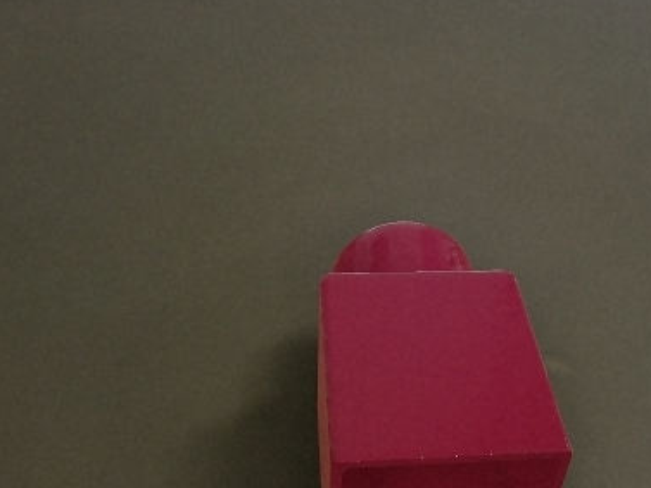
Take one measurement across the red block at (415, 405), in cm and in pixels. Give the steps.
True span ≈ 3.3 cm
Endpoints: (317, 410), (556, 399)
Span in the image = sqrt((556 - 317)^2 + (410 - 399)^2) = 239 px
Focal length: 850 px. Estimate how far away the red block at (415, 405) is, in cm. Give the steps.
Distance from the camera = focal length * true span / span in the image = 850 * 3.3 / 239 = 11.7 cm
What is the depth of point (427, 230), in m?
0.150
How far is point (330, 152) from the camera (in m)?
0.220
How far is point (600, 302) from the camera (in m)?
0.185
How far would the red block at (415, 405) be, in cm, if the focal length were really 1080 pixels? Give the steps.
Distance from the camera = focal length * true span / span in the image = 1080 * 3.3 / 239 = 14.9 cm
